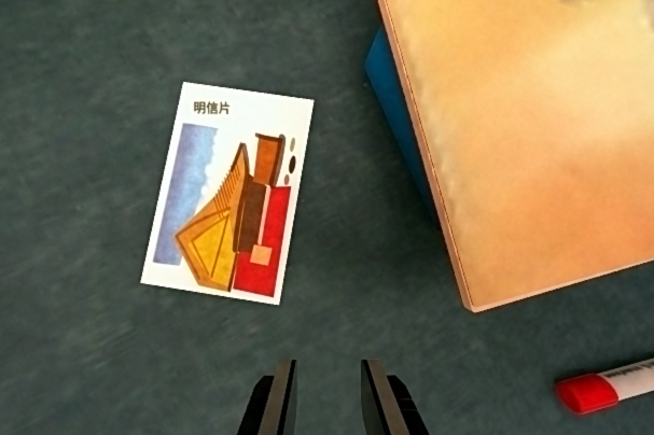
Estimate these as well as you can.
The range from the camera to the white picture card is 16.6 cm.
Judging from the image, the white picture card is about 14.5 cm long.
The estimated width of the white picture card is 9.4 cm.
